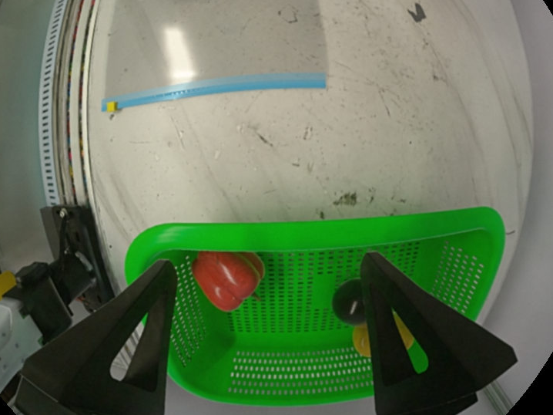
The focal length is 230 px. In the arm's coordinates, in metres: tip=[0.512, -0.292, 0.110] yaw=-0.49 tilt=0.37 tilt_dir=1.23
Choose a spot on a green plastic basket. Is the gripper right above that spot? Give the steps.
Green plastic basket: at (488, 236)
Spot straight below the gripper: (270, 229)
Error right in the picture ≈ 0.214 m
Error up in the picture ≈ -0.029 m
Picture right, in the arm's axes = (cos(yaw), sin(yaw)) = (cos(-0.49), sin(-0.49)) = (0.882, -0.471)
Picture up, in the arm's axes = (-sin(yaw), cos(yaw)) = (0.471, 0.882)
Move = error right × picture right + error up × picture up = 0.214 × (0.882, -0.471) + (-0.029) × (0.471, 0.882) = (0.175, -0.126) m
Target = tip + move = (0.512, -0.292) + (0.175, -0.126) = (0.687, -0.418) m
Distance to move = √(0.175² + (-0.126)²) = 0.216 m
Lined up (within 0.02 m)? 0.216 ≥ 0.02, so no
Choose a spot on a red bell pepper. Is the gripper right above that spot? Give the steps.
Red bell pepper: at (215, 269)
Spot straight below the gripper: (270, 229)
Error right in the picture ≈ -0.055 m
Error up in the picture ≈ -0.061 m
Picture right, in the arm's axes = (cos(yaw), sin(yaw)) = (cos(-0.49), sin(-0.49)) = (0.882, -0.471)
Picture up, in the arm's axes = (-sin(yaw), cos(yaw)) = (0.471, 0.882)
Move = error right × picture right + error up × picture up = -0.055 × (0.882, -0.471) + (-0.061) × (0.471, 0.882) = (-0.077, -0.028) m
Target = tip + move = (0.512, -0.292) + (-0.077, -0.028) = (0.435, -0.320) m
Distance to move = √((-0.077)² + (-0.028)²) = 0.082 m
Lined up (within 0.02 m)? 0.082 ≥ 0.02, so no
